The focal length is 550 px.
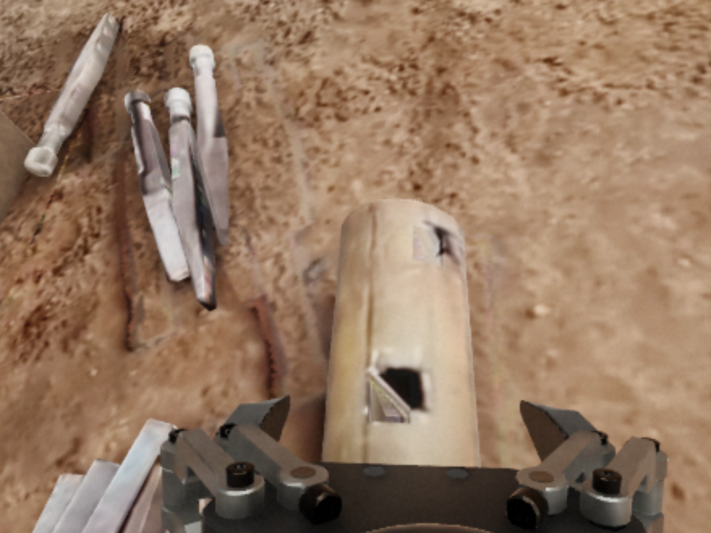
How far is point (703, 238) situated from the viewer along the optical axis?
269 millimetres

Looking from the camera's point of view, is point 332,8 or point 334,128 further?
point 332,8

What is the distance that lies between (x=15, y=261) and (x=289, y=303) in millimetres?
231

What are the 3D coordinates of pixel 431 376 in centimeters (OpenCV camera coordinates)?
(2.9, 4.2, 21.0)

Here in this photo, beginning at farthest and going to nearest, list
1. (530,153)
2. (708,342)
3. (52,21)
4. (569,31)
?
(52,21)
(569,31)
(530,153)
(708,342)

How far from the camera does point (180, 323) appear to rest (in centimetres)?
33.9

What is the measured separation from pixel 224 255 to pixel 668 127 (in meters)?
0.279

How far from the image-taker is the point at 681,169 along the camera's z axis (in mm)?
294

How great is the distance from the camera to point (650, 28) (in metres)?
0.361

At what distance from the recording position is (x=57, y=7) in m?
0.634

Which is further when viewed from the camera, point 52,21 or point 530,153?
point 52,21

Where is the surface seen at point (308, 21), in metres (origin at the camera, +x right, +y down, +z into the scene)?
(-0.039, -0.210, 0.480)

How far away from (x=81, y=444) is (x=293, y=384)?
12.4 cm

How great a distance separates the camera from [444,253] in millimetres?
246

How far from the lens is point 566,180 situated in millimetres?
312

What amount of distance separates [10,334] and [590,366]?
1.175 feet

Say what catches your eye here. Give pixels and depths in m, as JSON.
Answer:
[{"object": "tan wooden tube", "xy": [405, 290], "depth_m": 0.228}]

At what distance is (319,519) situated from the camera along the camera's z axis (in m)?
0.111
